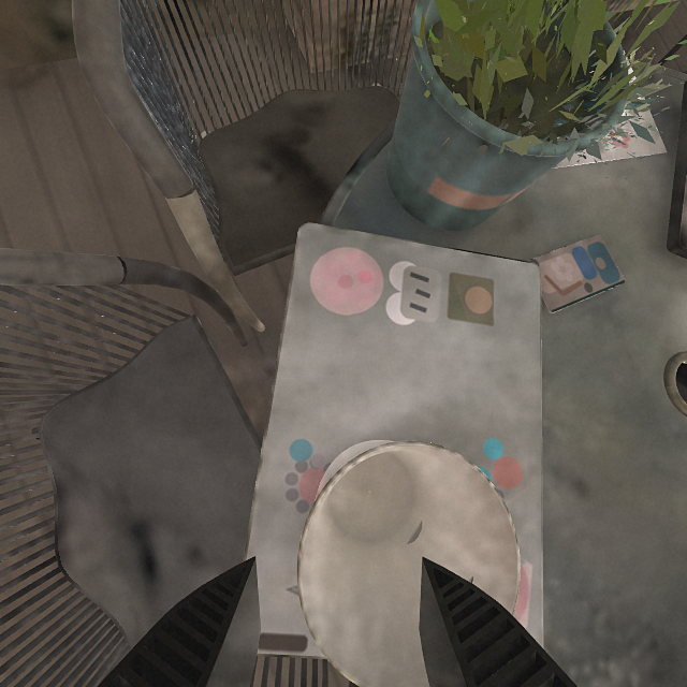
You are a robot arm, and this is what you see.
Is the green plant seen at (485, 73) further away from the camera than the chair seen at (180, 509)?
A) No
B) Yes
A
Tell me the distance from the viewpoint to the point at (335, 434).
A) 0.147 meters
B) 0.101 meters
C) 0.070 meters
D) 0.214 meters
D
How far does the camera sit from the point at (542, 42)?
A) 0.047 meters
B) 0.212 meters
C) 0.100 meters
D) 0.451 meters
B
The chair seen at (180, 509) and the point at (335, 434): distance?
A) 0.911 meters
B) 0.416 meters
B
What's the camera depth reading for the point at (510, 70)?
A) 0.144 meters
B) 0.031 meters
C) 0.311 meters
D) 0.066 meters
A
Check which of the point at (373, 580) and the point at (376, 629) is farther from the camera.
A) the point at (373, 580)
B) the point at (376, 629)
A
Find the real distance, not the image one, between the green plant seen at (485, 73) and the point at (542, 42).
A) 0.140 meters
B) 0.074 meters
A
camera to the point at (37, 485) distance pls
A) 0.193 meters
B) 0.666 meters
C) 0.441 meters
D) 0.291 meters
C
